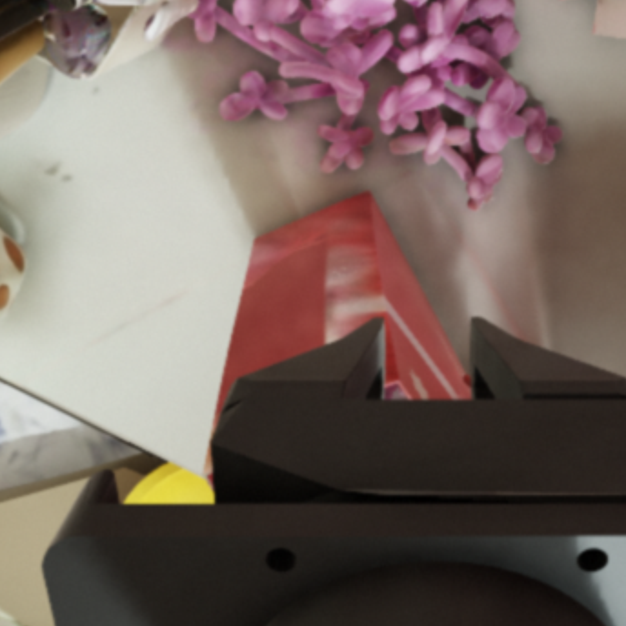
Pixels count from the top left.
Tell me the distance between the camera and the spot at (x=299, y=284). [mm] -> 378 mm
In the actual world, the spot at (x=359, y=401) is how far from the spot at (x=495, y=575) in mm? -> 35 mm
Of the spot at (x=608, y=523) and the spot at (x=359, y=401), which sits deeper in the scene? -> the spot at (x=359, y=401)
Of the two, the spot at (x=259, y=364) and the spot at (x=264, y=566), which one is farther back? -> the spot at (x=259, y=364)
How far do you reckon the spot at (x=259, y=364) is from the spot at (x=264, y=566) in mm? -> 213 mm
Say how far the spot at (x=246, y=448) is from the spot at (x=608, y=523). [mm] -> 52 mm
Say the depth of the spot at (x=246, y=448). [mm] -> 125 mm
